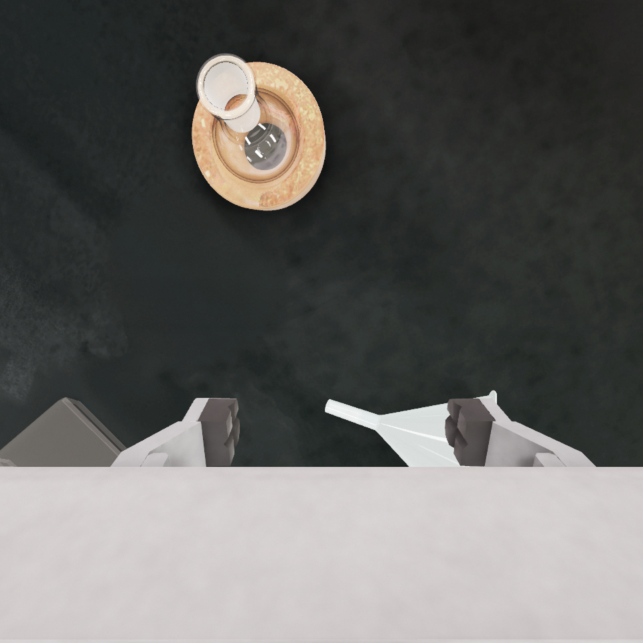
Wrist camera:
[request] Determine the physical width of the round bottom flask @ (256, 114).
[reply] 43 millimetres
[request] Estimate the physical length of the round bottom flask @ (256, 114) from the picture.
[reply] 69 millimetres
